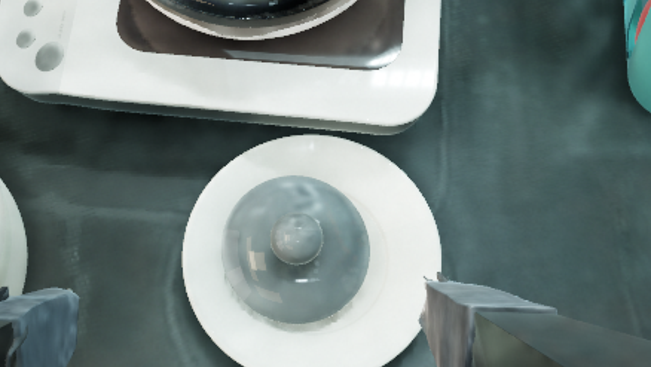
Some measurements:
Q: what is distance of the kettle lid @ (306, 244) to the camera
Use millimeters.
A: That's 285 mm.
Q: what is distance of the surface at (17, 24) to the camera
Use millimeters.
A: That's 318 mm.
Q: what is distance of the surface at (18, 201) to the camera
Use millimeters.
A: That's 318 mm.
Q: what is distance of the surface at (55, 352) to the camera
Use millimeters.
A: That's 136 mm.
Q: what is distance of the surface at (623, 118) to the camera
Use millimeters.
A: That's 342 mm.
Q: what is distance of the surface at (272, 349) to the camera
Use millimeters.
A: That's 294 mm.
